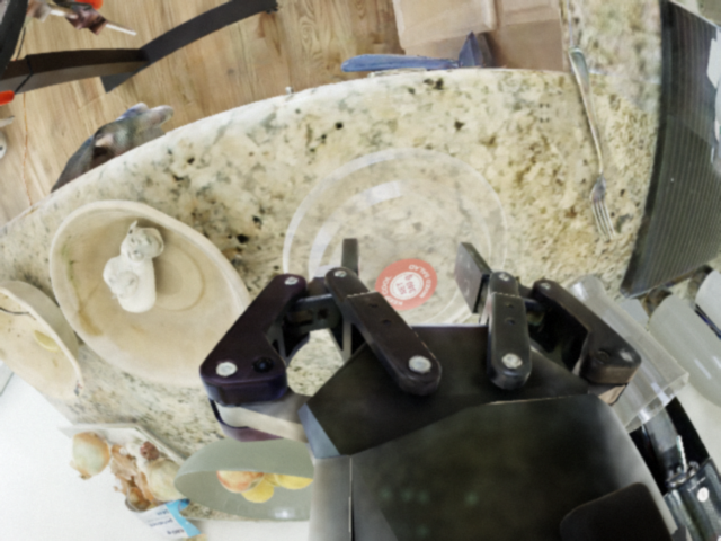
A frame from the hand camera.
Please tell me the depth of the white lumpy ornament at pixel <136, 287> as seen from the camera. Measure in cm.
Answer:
23.3 centimetres
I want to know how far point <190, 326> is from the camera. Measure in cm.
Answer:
30.9 centimetres
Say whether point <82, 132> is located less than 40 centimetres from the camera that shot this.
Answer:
no
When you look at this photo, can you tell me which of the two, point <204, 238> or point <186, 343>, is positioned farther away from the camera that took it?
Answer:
point <186, 343>
